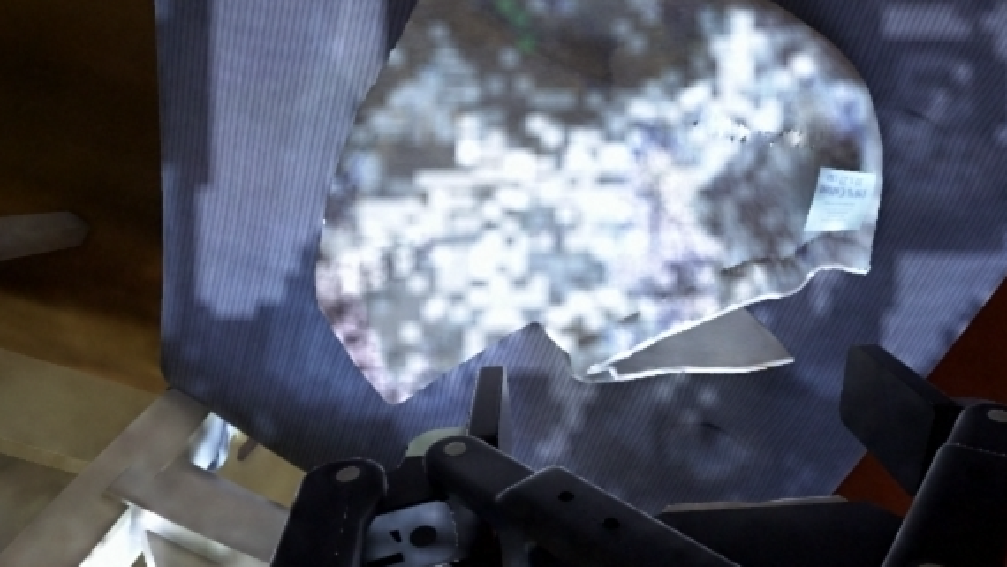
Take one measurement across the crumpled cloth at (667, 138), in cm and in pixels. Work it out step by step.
True size ≈ 20.6 cm
Opposite edges: (335, 169), (876, 119)
Size in pixels = sqrt((876 - 335)^2 + (169 - 119)^2) = 543 px
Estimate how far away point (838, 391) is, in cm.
31.8
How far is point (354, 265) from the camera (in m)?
0.200
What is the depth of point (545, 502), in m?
0.091
